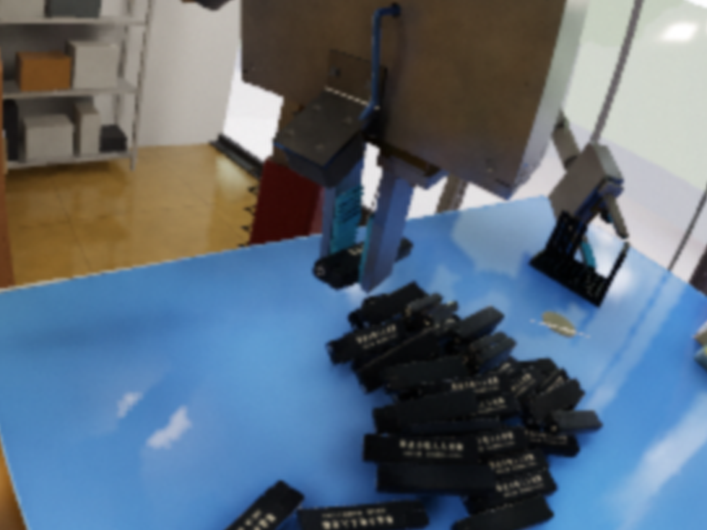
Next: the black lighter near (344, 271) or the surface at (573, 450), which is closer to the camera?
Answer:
black lighter near (344, 271)
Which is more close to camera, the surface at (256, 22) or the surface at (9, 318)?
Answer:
surface at (256, 22)
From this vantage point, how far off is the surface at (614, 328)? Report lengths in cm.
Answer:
56
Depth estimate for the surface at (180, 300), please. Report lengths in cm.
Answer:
38
